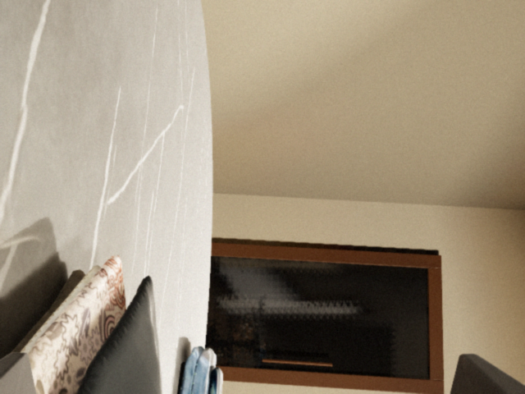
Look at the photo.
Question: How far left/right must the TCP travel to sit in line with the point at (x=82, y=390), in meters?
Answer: left: 0.094 m

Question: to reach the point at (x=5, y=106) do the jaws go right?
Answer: no

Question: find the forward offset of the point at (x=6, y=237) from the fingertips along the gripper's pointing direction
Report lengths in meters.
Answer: about 0.237 m

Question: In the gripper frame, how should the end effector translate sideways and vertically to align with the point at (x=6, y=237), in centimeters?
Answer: left: 15.4 cm; down: 10.8 cm

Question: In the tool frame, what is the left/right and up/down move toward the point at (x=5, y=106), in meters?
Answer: left: 0.149 m; down: 0.029 m

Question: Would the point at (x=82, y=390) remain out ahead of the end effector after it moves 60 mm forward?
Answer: yes

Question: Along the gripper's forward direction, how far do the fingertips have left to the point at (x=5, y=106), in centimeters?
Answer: about 26.4 cm

